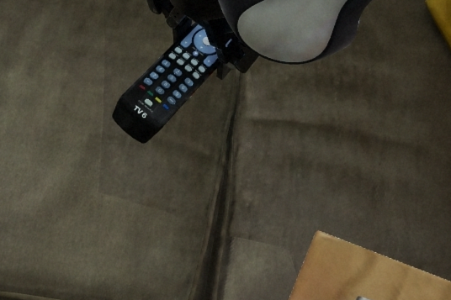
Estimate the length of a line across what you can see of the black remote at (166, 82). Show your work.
True size ≈ 4.8 cm
Opposite edges: (150, 66), (185, 101)
Apparent size = √((185 − 150)² + (101 − 66)²) = 49 px
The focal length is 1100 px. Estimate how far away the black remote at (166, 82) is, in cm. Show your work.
Distance = focal length × true size / apparent size = 1100 × 4.8 / 49 = 107.8 cm
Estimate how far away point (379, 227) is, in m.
1.167
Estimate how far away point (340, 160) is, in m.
1.199
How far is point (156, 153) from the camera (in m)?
1.191
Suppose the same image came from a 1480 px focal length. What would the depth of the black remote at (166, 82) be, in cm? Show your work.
Distance = focal length × true size / apparent size = 1480 × 4.8 / 49 = 145.0 cm
